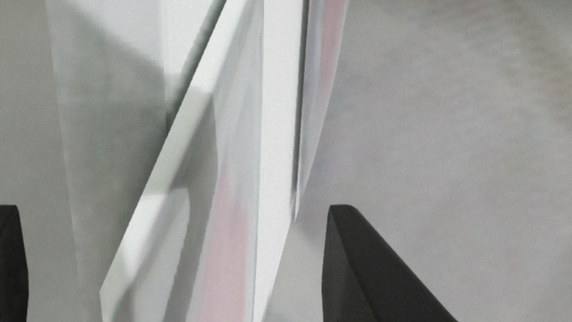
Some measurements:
Question: Depth estimate for the packet at (178, 249), please.
Answer: 0.130m

Question: Depth estimate for the surface at (151, 227), please.
Answer: 0.118m

Question: Depth estimate for the surface at (128, 311), please.
Answer: 0.114m

Question: Depth estimate for the surface at (121, 271), please.
Answer: 0.110m

